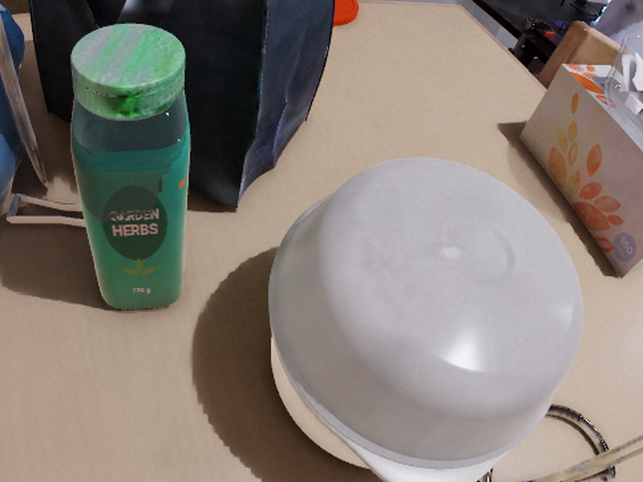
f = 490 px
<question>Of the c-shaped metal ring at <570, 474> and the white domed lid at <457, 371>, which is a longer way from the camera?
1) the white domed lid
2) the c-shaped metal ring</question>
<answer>2</answer>
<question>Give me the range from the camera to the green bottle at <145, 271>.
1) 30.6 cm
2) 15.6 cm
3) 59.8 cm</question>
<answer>1</answer>
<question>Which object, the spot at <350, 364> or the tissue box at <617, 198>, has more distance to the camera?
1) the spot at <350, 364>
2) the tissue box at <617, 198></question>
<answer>2</answer>
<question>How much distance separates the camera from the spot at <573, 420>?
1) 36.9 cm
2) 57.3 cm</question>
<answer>1</answer>
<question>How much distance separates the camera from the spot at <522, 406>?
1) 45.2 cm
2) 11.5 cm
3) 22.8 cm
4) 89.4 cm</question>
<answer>3</answer>
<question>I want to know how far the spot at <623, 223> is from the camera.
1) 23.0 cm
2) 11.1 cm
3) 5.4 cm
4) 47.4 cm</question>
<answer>4</answer>
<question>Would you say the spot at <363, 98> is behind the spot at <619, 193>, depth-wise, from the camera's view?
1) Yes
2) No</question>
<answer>1</answer>
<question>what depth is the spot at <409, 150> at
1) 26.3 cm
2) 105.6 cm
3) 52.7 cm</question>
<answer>3</answer>
